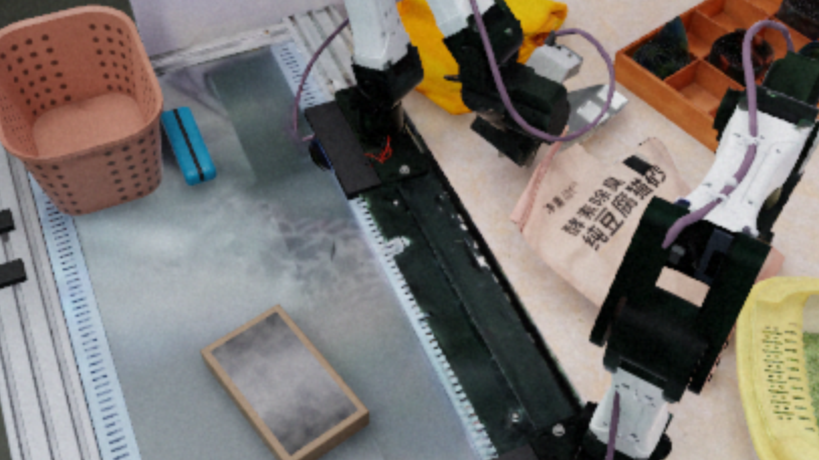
> the flat rectangular block at pixel (263, 358), width
[A] 0.22 meters [B] 0.11 meters
B
> How far is the perforated plastic basket at pixel (75, 91) away from the blue rounded block at pixel (182, 146)?
[A] 0.21 meters [B] 0.04 meters [C] 0.07 meters [D] 0.12 meters
A
> In terms of depth, which comes first from the camera: the flat rectangular block at pixel (263, 358) or the blue rounded block at pixel (182, 146)?
[A] the blue rounded block [B] the flat rectangular block
B
> From where this photo was taken, how far away is the perforated plastic basket?
[A] 1.42 meters [B] 2.22 meters
A
